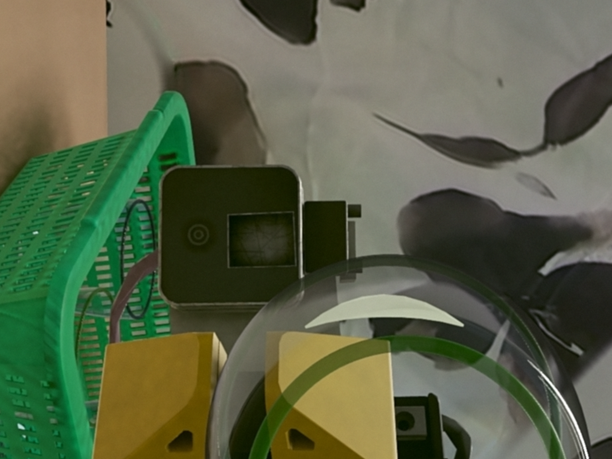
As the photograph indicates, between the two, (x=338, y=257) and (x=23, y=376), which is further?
(x=23, y=376)

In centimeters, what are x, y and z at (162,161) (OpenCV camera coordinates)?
(-9.7, -4.6, 64.3)

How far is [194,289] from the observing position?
269 millimetres

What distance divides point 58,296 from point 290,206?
178 mm

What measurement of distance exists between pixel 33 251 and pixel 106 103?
1.041 feet

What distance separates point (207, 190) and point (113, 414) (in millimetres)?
92

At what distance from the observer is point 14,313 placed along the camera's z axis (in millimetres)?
440

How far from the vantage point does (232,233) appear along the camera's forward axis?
283mm

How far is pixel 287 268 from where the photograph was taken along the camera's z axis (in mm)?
270

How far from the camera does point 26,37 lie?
0.621 m

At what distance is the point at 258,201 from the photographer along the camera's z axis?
10.73 inches

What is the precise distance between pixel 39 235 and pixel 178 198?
255mm

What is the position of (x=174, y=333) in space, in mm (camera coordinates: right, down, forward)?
(-41, 32, 293)

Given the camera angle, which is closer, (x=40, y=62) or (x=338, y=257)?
(x=338, y=257)

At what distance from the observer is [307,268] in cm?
27.6

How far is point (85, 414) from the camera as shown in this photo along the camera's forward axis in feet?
1.438

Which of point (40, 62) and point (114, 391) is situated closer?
point (114, 391)
